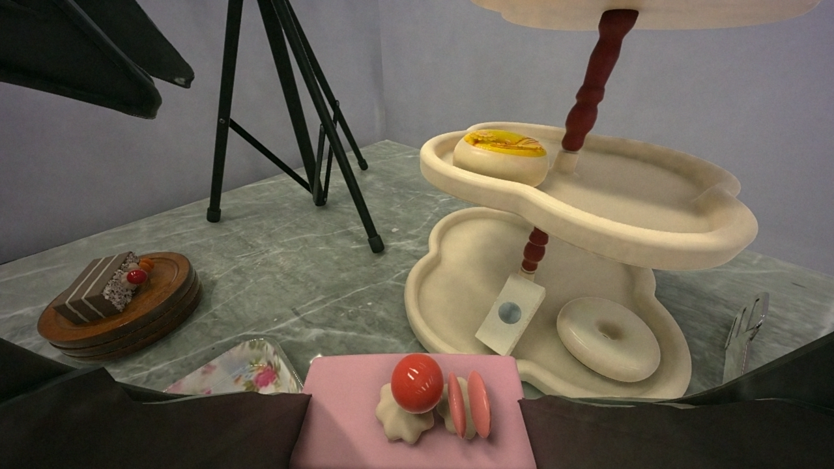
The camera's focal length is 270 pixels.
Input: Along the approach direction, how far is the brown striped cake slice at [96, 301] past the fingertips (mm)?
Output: 139 mm
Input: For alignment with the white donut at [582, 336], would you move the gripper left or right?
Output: right
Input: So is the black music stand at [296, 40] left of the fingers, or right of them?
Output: left
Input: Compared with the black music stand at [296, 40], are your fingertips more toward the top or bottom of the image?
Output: bottom
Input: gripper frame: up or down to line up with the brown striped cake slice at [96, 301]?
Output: down
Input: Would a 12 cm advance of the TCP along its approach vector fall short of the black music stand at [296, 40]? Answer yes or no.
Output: yes
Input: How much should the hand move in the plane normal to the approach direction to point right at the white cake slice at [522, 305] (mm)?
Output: right: 86 mm, down: 34 mm
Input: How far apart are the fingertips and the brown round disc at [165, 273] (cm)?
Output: 33.1 cm
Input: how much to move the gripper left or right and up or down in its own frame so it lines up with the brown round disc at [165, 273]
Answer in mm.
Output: left: 266 mm, down: 30 mm
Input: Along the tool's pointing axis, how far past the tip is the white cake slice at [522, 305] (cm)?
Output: 12.6 cm
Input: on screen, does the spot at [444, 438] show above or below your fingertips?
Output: below
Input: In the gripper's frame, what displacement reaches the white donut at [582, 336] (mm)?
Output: right: 136 mm, down: 59 mm, forward: 123 mm
